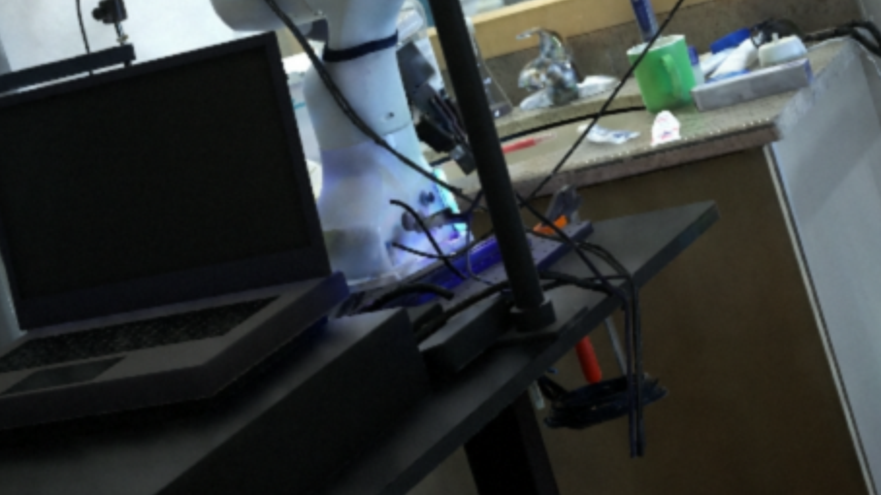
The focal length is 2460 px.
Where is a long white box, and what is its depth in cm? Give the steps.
Pixel: (722, 88)
Endpoints: (693, 101), (810, 71)
Apparent span = √((810 − 693)² + (101 − 71)²) = 121 px
Physical span ≈ 15.1 cm
Depth = focal length × physical span ÷ apparent span = 2460 × 15.1 ÷ 121 = 307.0 cm
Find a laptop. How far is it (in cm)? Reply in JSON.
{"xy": [163, 301], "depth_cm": 242.0}
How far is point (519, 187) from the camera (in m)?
3.056
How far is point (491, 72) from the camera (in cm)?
363.2
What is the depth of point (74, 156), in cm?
245.4
